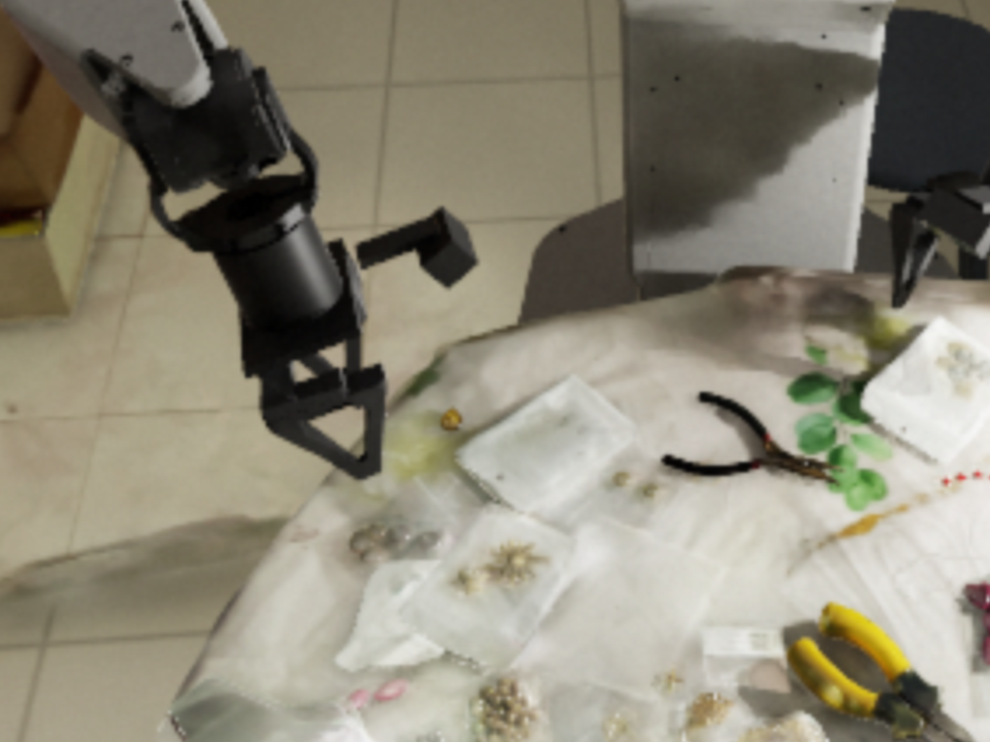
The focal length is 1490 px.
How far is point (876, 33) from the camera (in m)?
1.03
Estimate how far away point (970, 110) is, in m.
1.73
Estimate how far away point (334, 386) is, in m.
0.81
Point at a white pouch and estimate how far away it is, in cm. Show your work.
Pixel: (582, 421)
Opposite edges: (483, 486), (608, 402)
Span in the image = sqrt((608 - 483)^2 + (486 - 402)^2) = 151 px
Physical span ≈ 10.4 cm
Distance = focal length * physical span / span in the image = 1490 * 10.4 / 151 = 102.6 cm
